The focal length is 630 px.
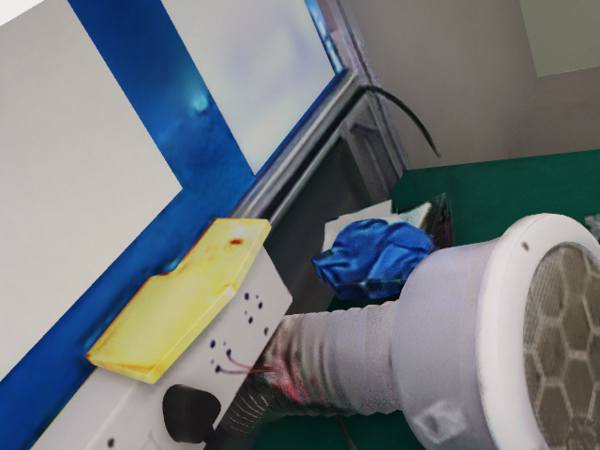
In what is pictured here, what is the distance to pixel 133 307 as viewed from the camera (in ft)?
1.60

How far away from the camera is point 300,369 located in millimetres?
528

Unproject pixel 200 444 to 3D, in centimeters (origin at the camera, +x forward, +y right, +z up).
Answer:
(47.1, -7.5, -16.5)

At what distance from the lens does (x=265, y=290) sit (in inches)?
21.41

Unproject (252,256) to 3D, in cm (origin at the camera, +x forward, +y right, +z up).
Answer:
(48.5, -3.7, -2.4)

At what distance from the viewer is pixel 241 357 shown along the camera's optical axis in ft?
1.69

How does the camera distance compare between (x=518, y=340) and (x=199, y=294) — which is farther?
(x=199, y=294)

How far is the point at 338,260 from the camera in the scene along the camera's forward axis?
0.64m

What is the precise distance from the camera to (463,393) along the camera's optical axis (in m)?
0.39

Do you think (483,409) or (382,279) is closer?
(483,409)

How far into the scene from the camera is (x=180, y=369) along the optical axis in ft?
1.50

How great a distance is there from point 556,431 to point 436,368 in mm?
81

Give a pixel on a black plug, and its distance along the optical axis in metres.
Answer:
[187, 406], 0.433 metres

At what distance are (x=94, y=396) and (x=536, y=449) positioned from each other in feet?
0.95

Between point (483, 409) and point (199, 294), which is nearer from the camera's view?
point (483, 409)

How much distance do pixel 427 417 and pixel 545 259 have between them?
0.13 m

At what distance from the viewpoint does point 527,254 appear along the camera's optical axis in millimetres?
394

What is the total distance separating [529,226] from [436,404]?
13.1cm
